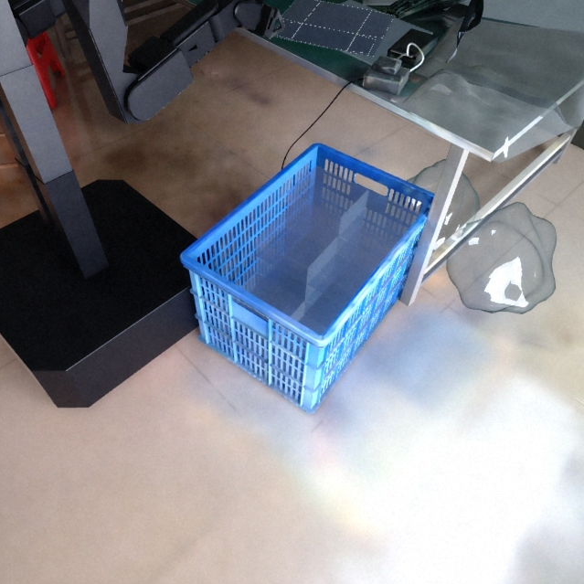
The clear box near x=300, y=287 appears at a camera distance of 1.62 m.
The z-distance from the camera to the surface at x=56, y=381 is 1.32 m.
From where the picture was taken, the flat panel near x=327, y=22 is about 1.44 m away.
